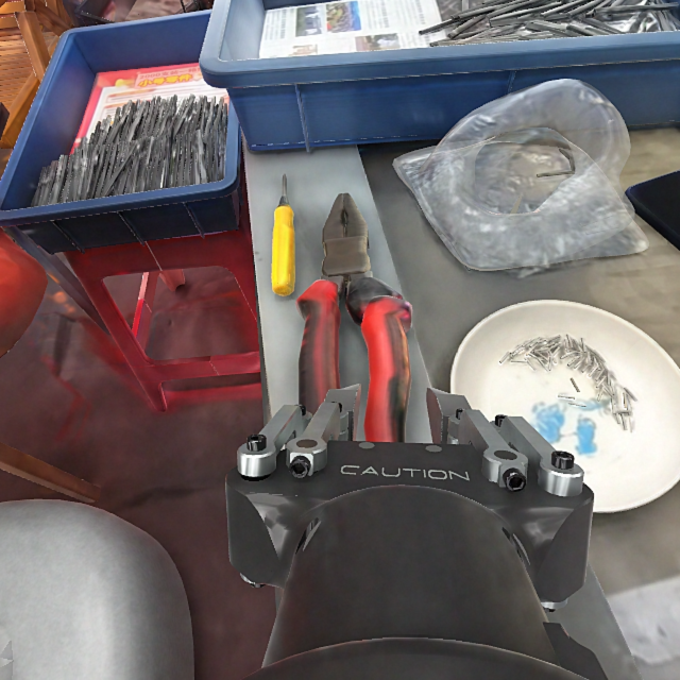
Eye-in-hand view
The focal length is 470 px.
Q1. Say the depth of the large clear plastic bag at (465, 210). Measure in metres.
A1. The camera is 0.302 m from the large clear plastic bag at (465, 210).

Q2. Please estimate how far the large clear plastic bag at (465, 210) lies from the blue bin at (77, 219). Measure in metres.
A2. 0.472 m

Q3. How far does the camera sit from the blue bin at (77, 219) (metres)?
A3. Roughly 0.558 m from the viewpoint.

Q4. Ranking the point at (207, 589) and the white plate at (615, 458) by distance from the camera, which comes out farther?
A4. The point at (207, 589) is farther.

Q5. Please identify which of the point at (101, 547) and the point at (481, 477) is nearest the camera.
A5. The point at (481, 477) is closer to the camera.

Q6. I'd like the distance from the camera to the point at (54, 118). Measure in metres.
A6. The point at (54, 118) sits about 0.675 m away.

